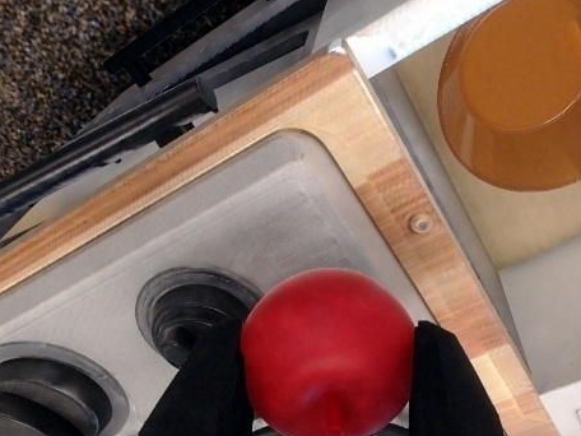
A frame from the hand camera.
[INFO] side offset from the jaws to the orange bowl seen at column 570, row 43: 9.6 centimetres to the right
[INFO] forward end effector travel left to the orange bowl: 14.4 centimetres
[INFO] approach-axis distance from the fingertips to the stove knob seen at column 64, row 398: 3.3 centimetres
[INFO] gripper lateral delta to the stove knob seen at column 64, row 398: 10.1 centimetres to the left
